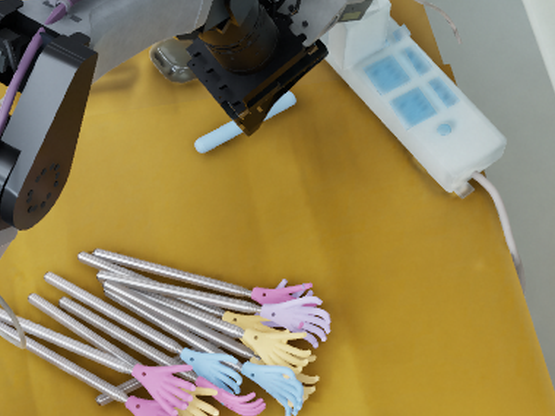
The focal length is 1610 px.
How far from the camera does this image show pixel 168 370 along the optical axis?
4.266ft

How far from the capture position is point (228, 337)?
4.367ft

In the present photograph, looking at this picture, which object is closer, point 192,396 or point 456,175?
point 192,396

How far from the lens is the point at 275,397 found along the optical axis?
1318mm

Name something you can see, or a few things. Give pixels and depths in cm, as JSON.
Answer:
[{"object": "silver rod", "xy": [212, 368], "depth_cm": 131.6}, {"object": "white power strip", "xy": [427, 92], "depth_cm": 145.0}]

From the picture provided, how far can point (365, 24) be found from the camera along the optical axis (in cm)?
141.7

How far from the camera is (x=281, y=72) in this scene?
1345 millimetres

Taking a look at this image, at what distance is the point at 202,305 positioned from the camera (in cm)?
134.8

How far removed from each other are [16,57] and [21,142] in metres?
0.059

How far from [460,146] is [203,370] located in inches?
12.14

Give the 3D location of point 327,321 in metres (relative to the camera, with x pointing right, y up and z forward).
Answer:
(0.041, -0.094, 1.319)

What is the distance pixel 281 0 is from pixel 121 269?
0.863 ft

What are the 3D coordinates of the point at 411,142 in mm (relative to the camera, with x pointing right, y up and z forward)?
(119, 59, 1435)

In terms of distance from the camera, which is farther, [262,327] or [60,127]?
[262,327]

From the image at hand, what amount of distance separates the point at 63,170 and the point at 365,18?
1.448 feet

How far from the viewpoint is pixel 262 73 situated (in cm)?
134.1

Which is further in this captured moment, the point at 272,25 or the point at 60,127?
the point at 272,25

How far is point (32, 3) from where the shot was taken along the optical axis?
3.422 feet
